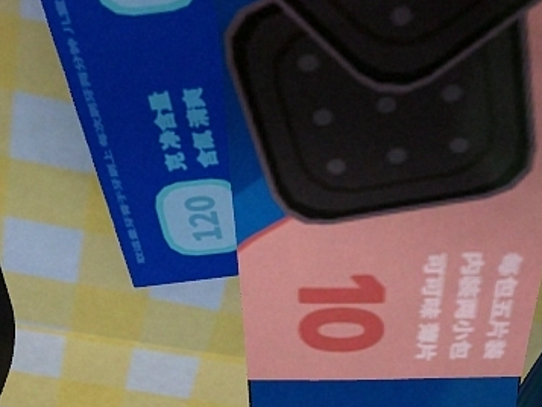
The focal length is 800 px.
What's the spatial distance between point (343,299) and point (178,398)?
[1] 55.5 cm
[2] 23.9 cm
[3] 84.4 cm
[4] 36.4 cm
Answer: 2
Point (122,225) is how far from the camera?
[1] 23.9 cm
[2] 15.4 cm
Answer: 1
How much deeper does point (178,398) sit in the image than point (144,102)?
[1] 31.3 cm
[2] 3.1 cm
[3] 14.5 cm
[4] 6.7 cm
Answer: 3
